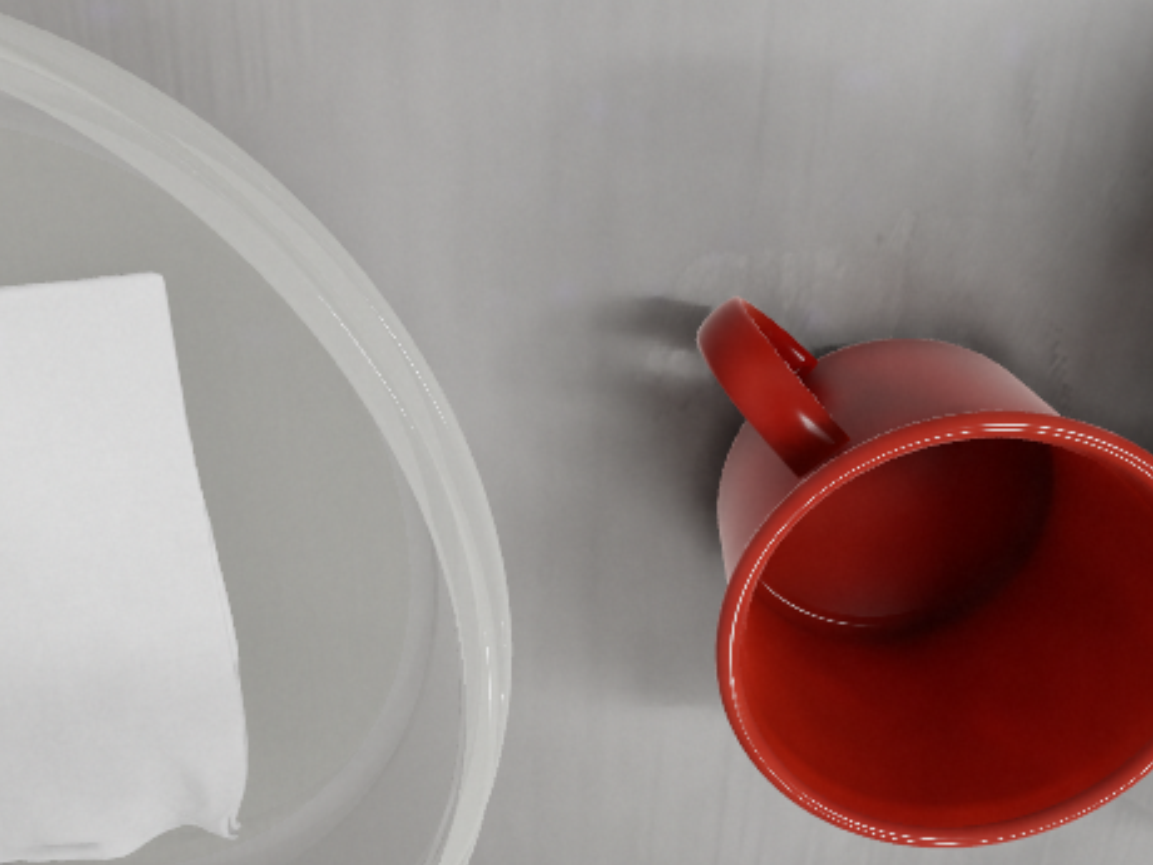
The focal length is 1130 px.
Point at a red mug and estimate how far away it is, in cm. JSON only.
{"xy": [911, 623], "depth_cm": 29.3}
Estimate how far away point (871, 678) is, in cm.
27.7
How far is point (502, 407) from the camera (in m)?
0.281
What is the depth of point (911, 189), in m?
0.250
